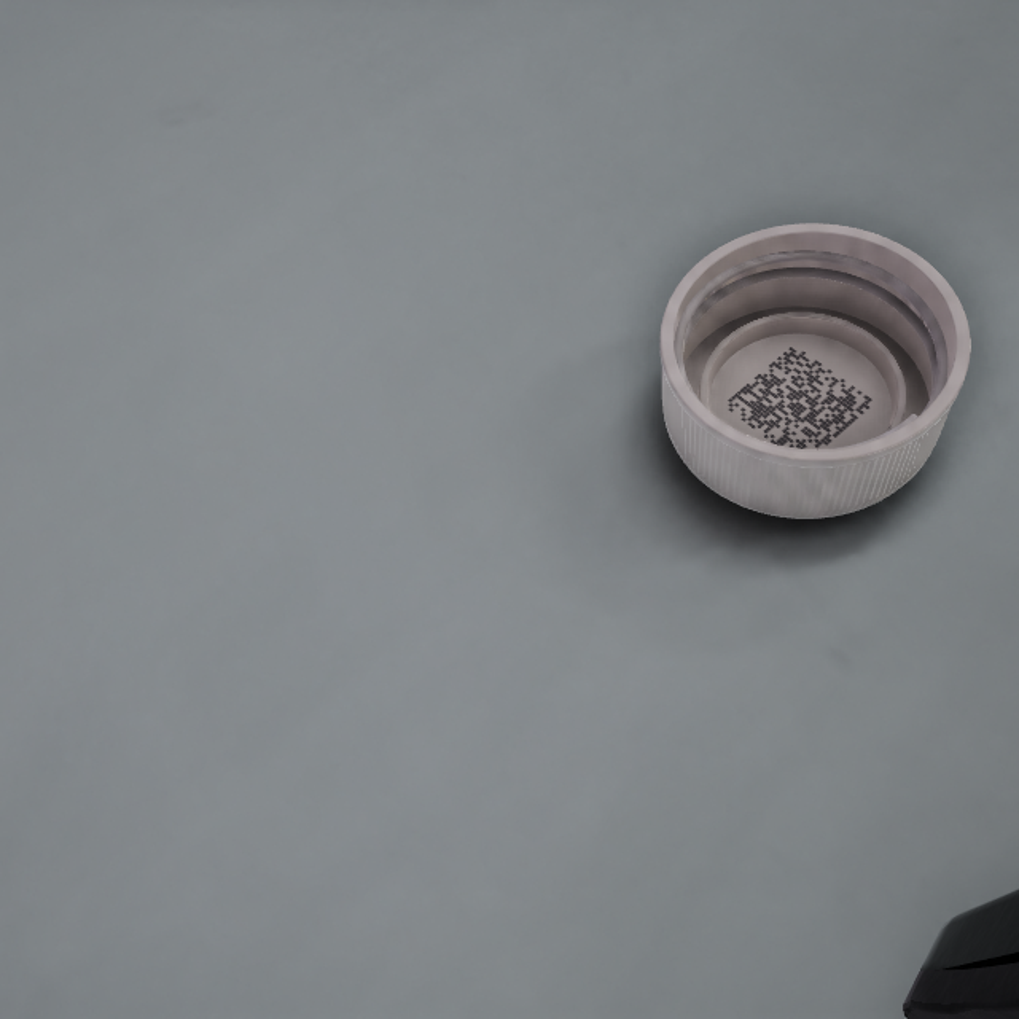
Q1. Estimate the white bottle cap's real width, not how big it looks in the image. Tell me briefly.
A1. That'd be about 2.9 cm.

Q2. Estimate the camera's range to the white bottle cap. Tell me briefly.
A2. That's 14.8 cm.

